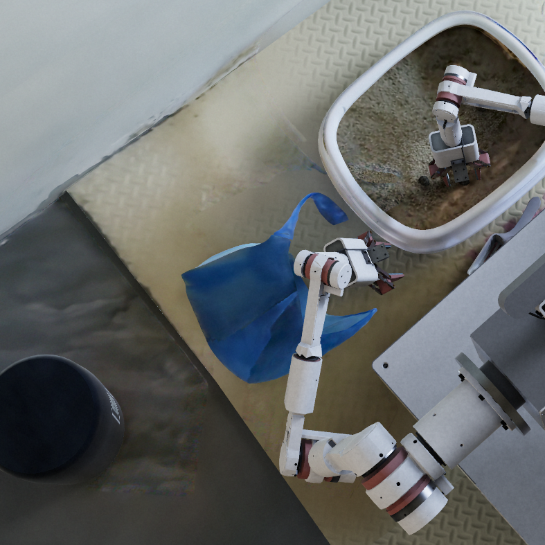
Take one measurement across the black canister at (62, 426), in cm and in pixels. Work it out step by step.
Physical size ≈ 25.0 cm
Edges: (62, 356), (62, 484)
Size in pixels = 484 - 356 = 128 px
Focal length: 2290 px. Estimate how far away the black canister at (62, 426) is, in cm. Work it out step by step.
Distance = focal length × physical size / size in pixels = 2290 × 25.0 / 128 = 447.3 cm
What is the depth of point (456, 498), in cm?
436.0
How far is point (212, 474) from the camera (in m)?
4.437
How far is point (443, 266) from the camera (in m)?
4.457
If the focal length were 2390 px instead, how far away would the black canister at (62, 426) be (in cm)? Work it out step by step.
Distance = focal length × physical size / size in pixels = 2390 × 25.0 / 128 = 466.8 cm
